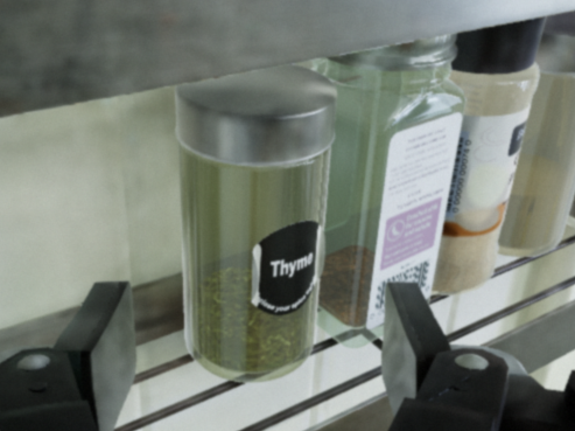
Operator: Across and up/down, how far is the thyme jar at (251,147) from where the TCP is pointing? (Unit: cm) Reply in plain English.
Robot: Needs 0.2 cm left and 2.8 cm up to point at the thyme jar at (251,147).
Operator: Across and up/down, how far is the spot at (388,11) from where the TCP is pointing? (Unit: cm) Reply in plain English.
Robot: Needs 2.7 cm right and 6.2 cm up to point at the spot at (388,11).
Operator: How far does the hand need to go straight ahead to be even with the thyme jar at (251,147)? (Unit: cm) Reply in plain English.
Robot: 4.1 cm.
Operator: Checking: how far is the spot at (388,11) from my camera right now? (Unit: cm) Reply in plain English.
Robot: Maybe 15.6 cm.
